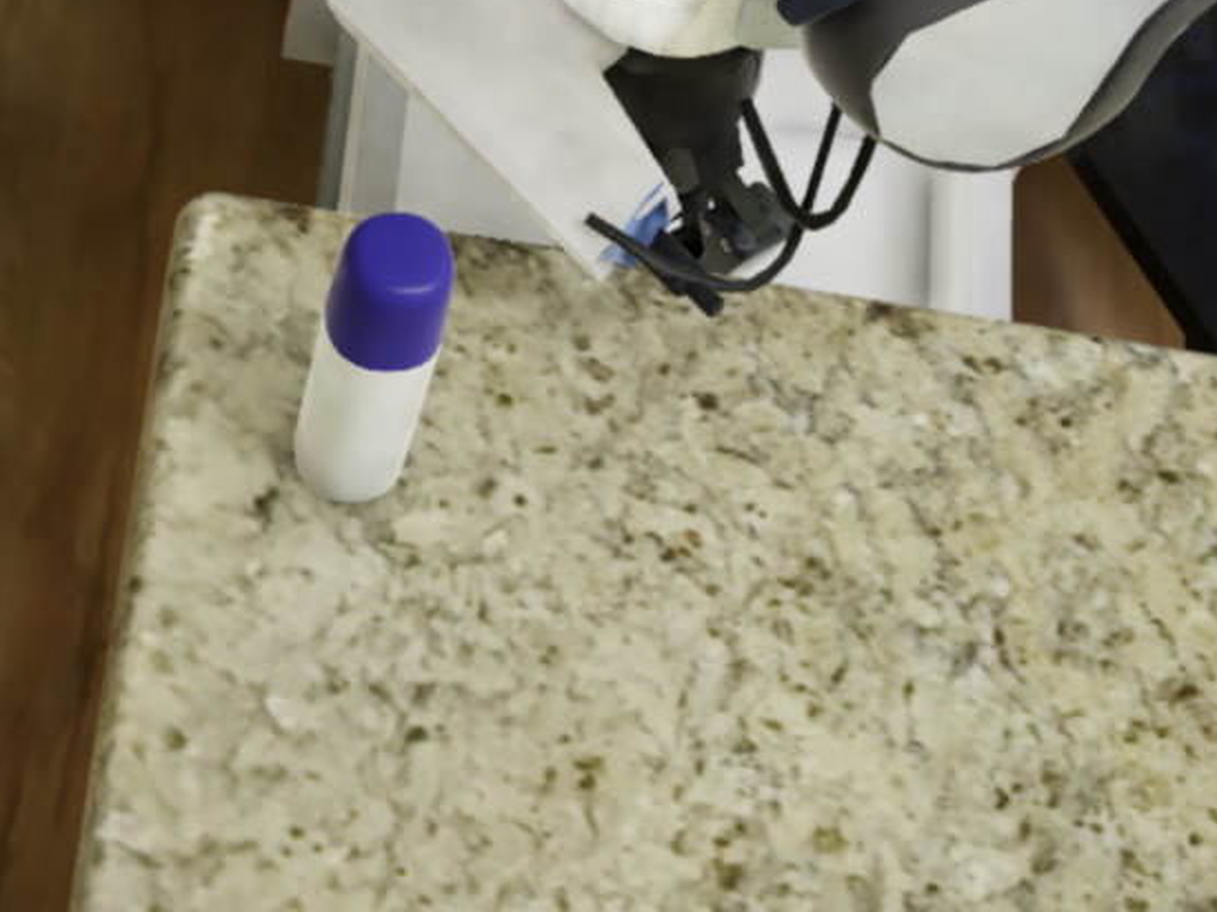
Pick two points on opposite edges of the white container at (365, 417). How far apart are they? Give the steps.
Actual span ≈ 3.5 cm
Edges: (304, 399), (412, 432)
Span in pixels = √((412 − 304)² + (432 − 399)²) = 113 px
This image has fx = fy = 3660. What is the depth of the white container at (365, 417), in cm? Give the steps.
Distance from the camera = focal length × actual span ÷ span in pixels = 3660 × 3.5 ÷ 113 = 113.4 cm
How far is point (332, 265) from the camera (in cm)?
121.0
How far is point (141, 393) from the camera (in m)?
2.133
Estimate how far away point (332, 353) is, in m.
1.099
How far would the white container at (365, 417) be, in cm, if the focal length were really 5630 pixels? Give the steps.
Distance from the camera = focal length × actual span ÷ span in pixels = 5630 × 3.5 ÷ 113 = 174.4 cm
